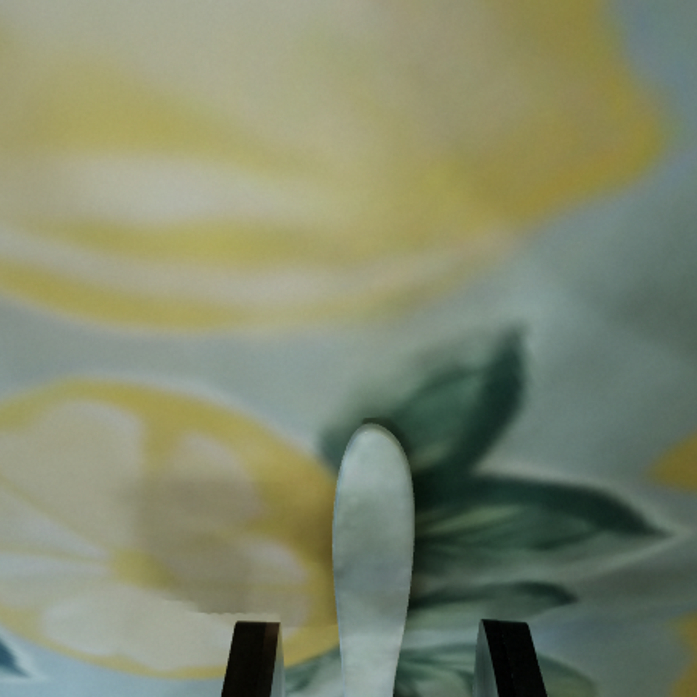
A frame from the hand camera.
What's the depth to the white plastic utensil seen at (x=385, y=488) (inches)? 3.8 inches
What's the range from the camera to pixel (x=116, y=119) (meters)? 0.066 meters
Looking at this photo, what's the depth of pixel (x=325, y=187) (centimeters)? 7.0 centimeters
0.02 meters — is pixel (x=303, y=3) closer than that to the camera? no
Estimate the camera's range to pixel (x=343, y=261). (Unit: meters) 0.076 meters
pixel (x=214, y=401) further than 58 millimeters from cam yes
